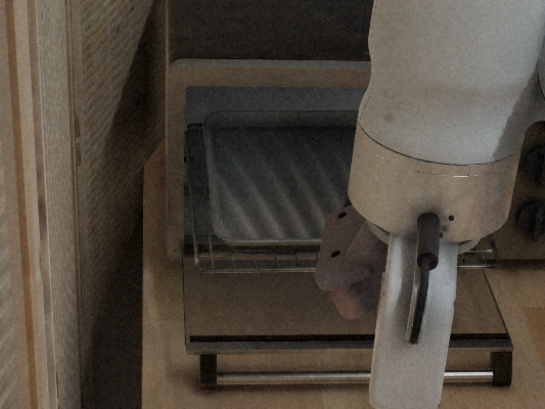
**Question:** What's the camera depth reading for the surface at (348, 126)? Answer in a sentence.
**Answer:** Its depth is about 1.46 m.

**Question:** Which one is farther, camera-wise: the surface at (513, 121) or the surface at (220, 228)? Answer in a sentence.
**Answer:** The surface at (220, 228) is further away.

**Question:** Tell me how far into the scene the surface at (425, 128) sits, measured from the camera. Answer in a sentence.
**Answer:** Its depth is about 0.73 m.

**Question:** Estimate the true distance between the surface at (425, 128) and the surface at (418, 70). Tell me briefly.
**Answer:** Straight line: 0.03 m.

**Question:** Out of the surface at (229, 335) and the surface at (418, 70), which is closer in? Tell me briefly.
**Answer:** the surface at (418, 70)

